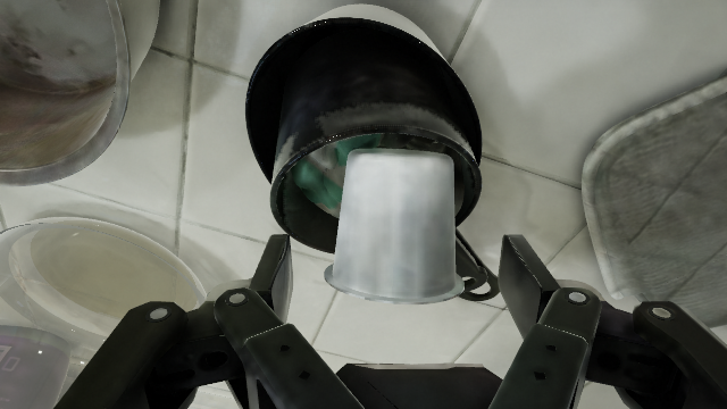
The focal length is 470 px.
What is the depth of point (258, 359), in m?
0.10
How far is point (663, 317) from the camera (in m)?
0.11
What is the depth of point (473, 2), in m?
0.19
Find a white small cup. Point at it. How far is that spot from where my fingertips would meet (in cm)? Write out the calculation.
Where the fingertips would meet: at (393, 247), depth ≈ 17.6 cm
White small cup: at (402, 238), depth ≈ 14.5 cm
Ahead = object depth - fingertip depth = 14.5 - 17.6 = -3.1 cm
Right of the fingertips ≈ 0.1 cm
Down from the fingertips ≈ -0.6 cm
Total distance = √(ahead² + right² + down²) = √((-3.1)² + 0.1² + (-0.6)²) = 3.2 cm
